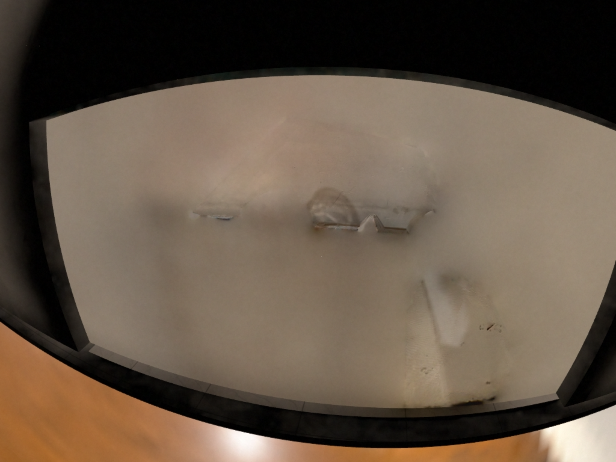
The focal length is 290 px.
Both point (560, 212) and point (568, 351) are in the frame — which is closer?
point (560, 212)

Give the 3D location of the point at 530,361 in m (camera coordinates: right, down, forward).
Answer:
(0.889, 0.523, 0.849)

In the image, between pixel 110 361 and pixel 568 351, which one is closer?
pixel 568 351

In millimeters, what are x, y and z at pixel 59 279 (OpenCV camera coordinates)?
(-1194, 233, 1033)

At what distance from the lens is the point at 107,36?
638mm

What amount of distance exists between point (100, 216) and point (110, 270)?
0.751ft

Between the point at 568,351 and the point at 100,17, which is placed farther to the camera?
the point at 568,351

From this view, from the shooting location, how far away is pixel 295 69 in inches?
25.04

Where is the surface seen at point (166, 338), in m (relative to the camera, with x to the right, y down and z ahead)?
(-0.589, 0.447, 1.063)

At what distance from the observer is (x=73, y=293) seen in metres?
1.117

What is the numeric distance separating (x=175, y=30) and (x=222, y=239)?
2.112 ft

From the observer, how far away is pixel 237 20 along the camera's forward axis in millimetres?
592

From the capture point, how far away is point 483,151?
0.687m

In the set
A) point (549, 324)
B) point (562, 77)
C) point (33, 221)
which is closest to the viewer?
point (562, 77)

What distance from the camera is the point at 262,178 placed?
807 millimetres

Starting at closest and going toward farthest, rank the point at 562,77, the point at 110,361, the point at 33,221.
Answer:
1. the point at 562,77
2. the point at 33,221
3. the point at 110,361

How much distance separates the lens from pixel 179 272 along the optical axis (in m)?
0.948

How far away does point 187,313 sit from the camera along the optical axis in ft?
3.271

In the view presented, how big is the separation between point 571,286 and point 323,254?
926 millimetres

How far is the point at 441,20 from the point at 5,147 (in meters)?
1.844

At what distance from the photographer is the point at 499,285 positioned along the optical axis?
2.580ft

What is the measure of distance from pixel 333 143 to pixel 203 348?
0.895 meters

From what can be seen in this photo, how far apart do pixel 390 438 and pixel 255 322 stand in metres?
0.663
